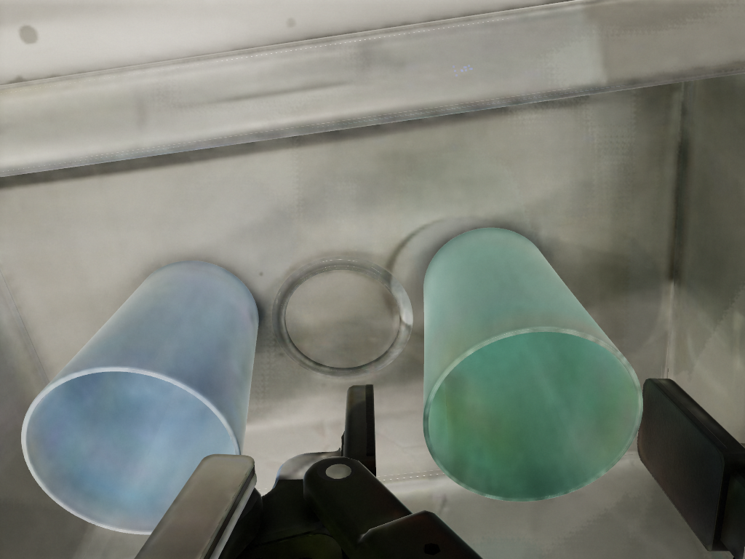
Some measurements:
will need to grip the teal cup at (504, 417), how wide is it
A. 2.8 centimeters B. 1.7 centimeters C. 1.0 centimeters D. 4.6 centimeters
D.
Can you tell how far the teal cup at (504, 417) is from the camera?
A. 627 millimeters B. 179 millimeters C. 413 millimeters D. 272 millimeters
B.
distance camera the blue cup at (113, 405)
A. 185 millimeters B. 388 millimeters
A.
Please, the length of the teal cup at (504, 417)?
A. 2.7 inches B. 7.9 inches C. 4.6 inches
A.
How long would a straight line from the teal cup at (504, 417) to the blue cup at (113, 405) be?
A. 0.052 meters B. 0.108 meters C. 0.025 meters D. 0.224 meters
B.
